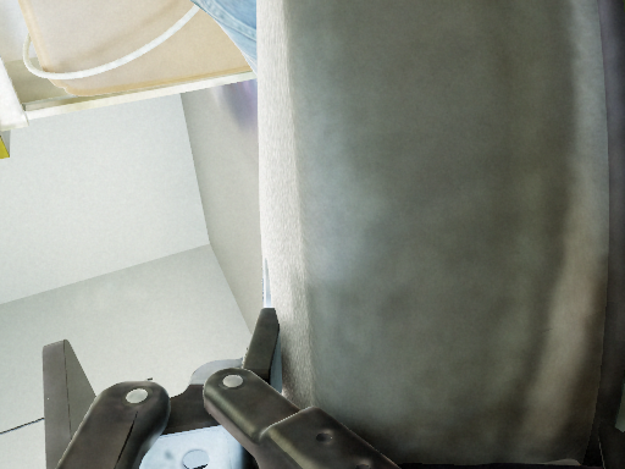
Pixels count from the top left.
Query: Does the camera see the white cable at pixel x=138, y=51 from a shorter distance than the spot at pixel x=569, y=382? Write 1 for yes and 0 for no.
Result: 0
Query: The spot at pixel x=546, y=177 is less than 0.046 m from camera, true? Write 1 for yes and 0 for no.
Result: 0
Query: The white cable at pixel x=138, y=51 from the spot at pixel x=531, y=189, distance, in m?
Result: around 0.535 m
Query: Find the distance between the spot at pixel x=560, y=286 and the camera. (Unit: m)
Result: around 0.082 m
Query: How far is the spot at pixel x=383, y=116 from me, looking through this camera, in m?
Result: around 0.085 m
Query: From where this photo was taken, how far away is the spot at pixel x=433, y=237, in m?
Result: around 0.083 m
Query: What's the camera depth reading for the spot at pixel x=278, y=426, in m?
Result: around 0.086 m
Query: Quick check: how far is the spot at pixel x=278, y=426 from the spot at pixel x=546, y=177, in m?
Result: around 0.060 m
